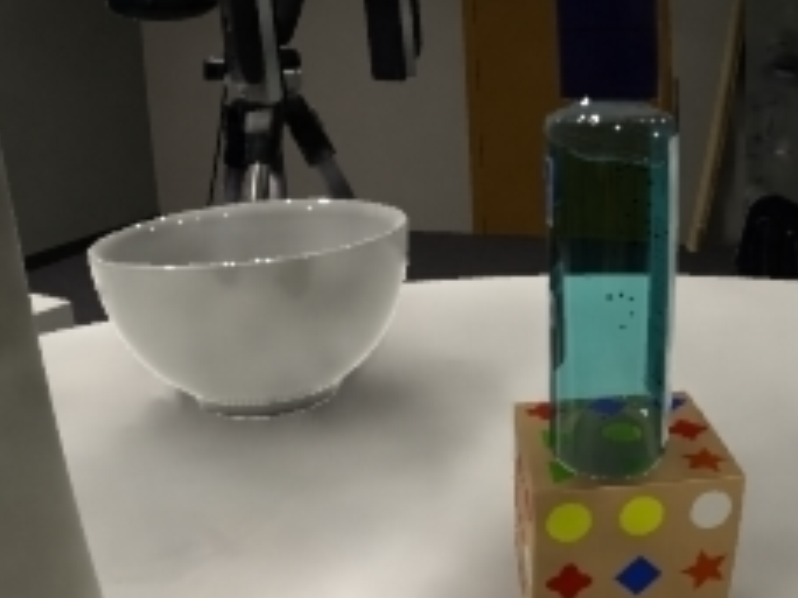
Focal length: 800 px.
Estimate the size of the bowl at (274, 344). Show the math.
True size ≈ 12.7 cm
Opposite edges: (105, 309), (394, 309)
Apparent size = 394 - 105 = 289 px
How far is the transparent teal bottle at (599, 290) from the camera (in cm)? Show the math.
True size ≈ 2.8 cm
Opposite edges: (549, 290), (674, 290)
Apparent size = 674 - 549 = 125 px
Distance = focal length × true size / apparent size = 800 × 2.8 / 125 = 17.9 cm
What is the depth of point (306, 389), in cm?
35.3
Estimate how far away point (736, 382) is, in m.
0.367
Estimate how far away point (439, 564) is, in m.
0.247
